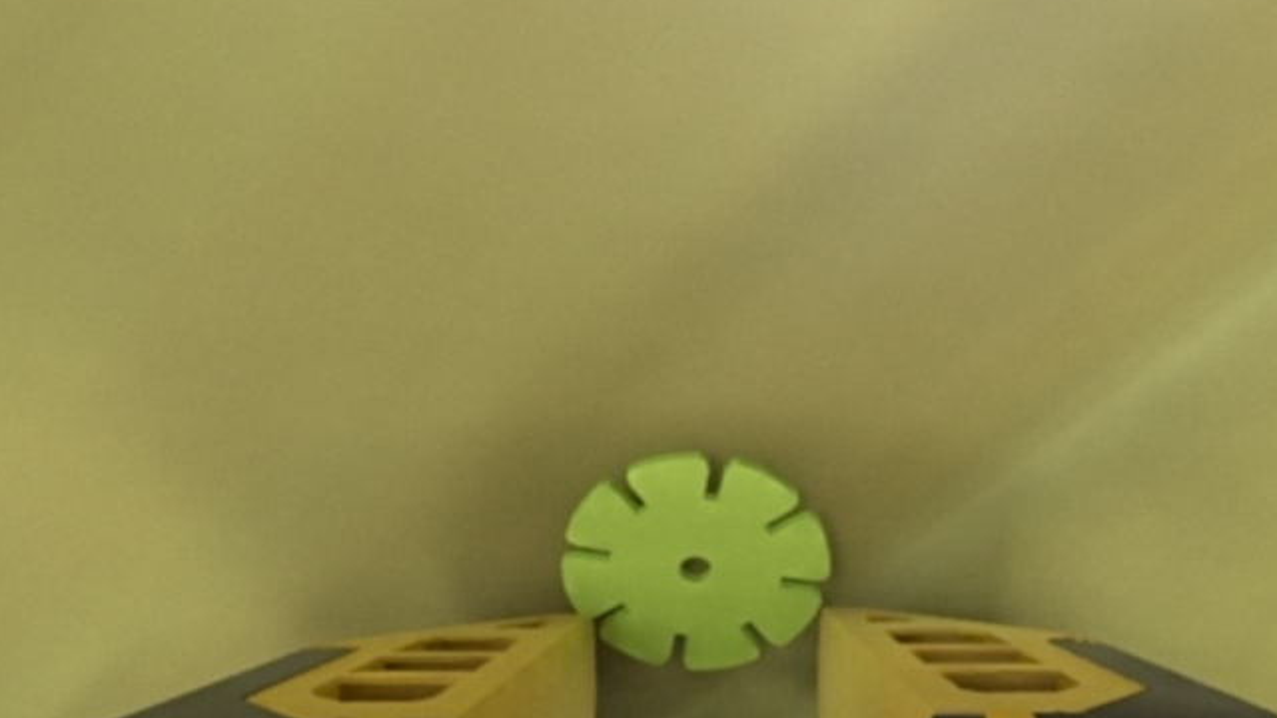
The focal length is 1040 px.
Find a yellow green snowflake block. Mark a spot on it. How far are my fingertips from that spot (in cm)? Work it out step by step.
Where the fingertips would meet: at (710, 666), depth ≈ 13.6 cm
Yellow green snowflake block: at (687, 605), depth ≈ 13.1 cm
Ahead = object depth − fingertip depth = 13.1 − 13.6 = -0.5 cm
Right of the fingertips ≈ -0.3 cm
Down from the fingertips ≈ -1.0 cm
Straight-line distance = √(ahead² + right² + down²) = √((-0.5)² + (-0.3)² + (-1.0)²) = 1.2 cm
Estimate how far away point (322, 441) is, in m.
0.124
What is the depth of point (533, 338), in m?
0.118
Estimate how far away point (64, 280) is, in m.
0.116
